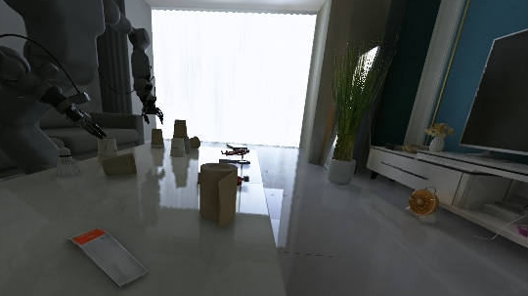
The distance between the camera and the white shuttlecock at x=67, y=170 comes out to 62 centimetres.
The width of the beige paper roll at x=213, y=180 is 7 centimetres.
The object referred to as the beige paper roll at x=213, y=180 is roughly 12 centimetres long.
